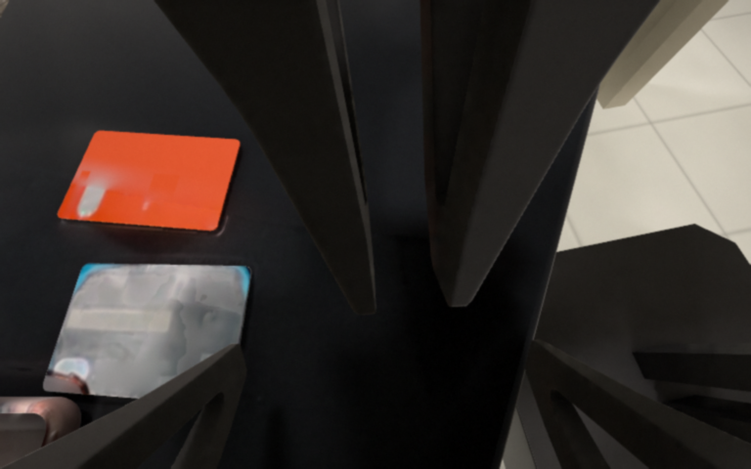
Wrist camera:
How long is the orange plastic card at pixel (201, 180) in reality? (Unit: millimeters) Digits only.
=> 85
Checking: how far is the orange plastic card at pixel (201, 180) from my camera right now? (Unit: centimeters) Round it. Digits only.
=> 16
